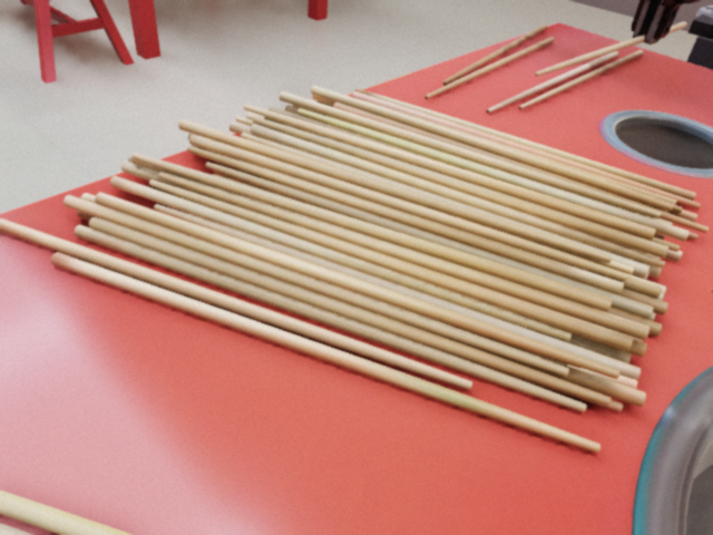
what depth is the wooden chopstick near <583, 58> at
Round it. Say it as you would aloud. fifty-two centimetres
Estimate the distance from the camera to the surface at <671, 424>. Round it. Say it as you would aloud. twenty-seven centimetres
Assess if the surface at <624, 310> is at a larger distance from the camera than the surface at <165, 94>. no
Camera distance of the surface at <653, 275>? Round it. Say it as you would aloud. thirty-six centimetres
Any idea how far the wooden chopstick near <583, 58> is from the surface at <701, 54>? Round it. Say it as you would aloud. thirty-eight centimetres
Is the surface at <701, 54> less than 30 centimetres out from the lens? no
